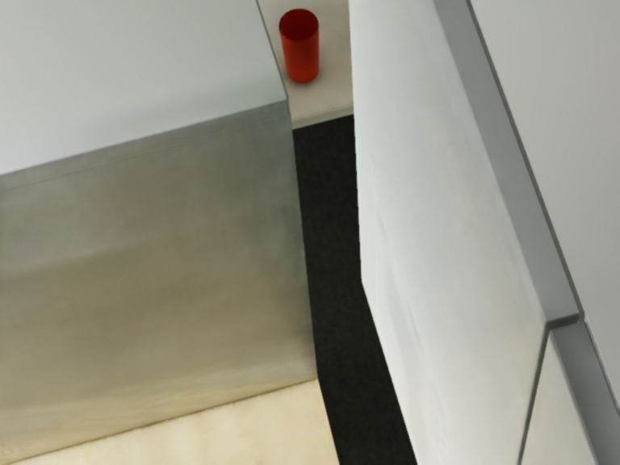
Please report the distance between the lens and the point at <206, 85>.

1.49 meters.

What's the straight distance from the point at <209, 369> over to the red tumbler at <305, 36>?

0.67 meters.

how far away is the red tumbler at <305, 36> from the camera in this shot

2.46 meters.

